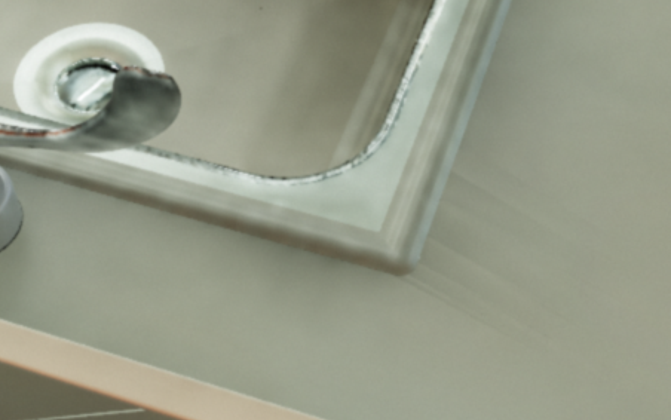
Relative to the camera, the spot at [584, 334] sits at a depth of 19.9 inches.
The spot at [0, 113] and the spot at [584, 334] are 11.2 inches apart.
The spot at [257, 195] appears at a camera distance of 21.5 inches.
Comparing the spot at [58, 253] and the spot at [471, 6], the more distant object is the spot at [471, 6].
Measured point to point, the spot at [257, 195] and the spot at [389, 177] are 2.3 inches apart.
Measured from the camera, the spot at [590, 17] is 24.1 inches away.
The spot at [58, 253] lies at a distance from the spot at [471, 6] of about 9.3 inches.
